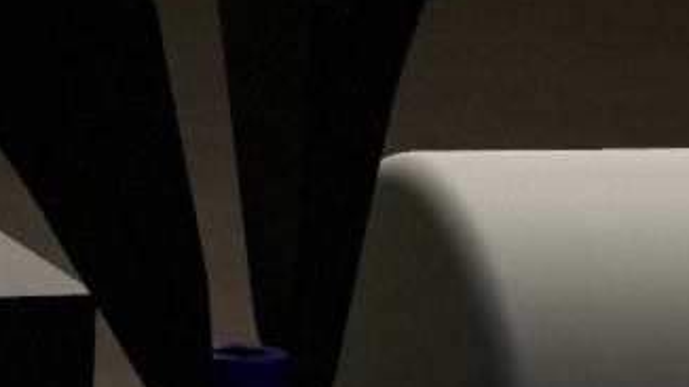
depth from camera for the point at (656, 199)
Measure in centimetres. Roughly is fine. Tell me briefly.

That's 111 centimeters.

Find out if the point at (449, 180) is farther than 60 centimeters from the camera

Yes

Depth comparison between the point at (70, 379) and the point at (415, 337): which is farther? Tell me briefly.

It would be the point at (415, 337).

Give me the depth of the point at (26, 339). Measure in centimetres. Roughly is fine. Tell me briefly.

About 91 centimeters.

